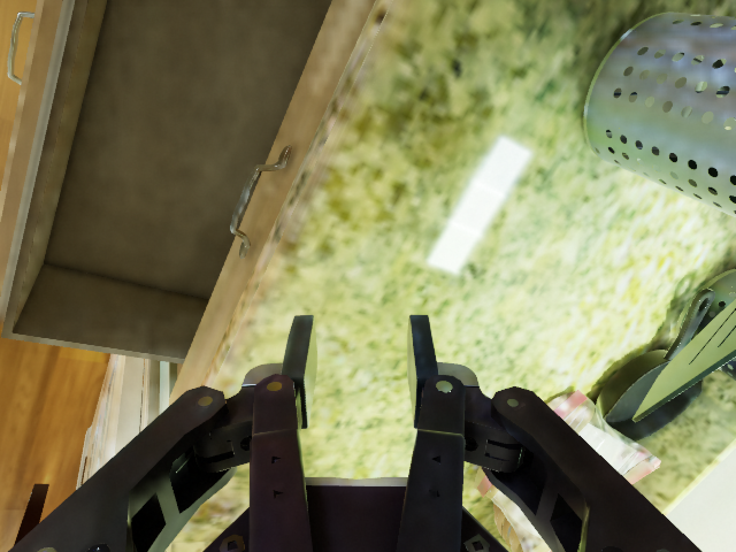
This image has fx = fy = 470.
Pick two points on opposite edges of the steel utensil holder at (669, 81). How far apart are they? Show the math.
Actual size: about 13.0 cm
Opposite edges: (659, 13), (659, 185)
Size in pixels = 185 - 13 = 172 px
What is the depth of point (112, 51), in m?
0.607
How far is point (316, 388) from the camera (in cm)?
45.9
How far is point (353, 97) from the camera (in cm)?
32.7
